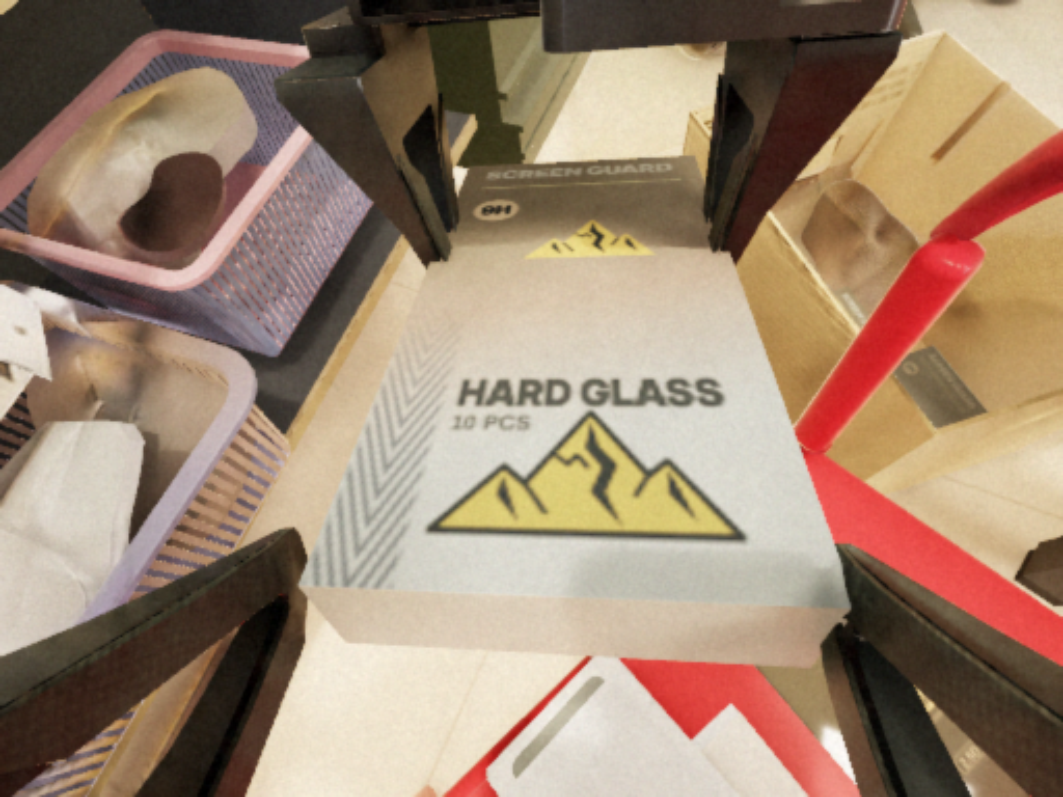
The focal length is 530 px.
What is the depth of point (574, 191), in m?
0.20
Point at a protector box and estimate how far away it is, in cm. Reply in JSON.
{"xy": [542, 358], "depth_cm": 13.0}
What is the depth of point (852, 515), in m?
0.31
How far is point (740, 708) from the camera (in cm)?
27.5
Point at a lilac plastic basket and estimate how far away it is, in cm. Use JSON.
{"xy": [104, 324], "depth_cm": 42.0}
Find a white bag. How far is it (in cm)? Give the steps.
Pixel: (94, 459)
Edges: (28, 440), (130, 518)
Apparent size = sqrt((130 - 28)^2 + (518 - 440)^2) = 128 px
Actual size: about 8.5 cm
Distance from the camera = focal length * actual size / apparent size = 530 * 8.5 / 128 = 35.2 cm
